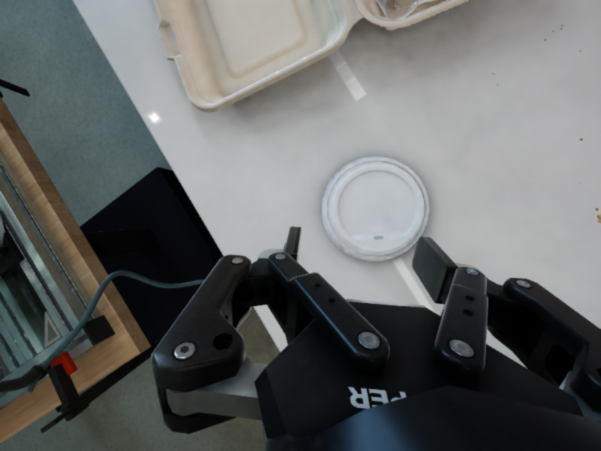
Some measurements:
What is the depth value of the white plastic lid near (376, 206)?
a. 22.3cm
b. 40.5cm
a
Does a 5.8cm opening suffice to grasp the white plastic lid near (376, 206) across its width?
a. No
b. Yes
a
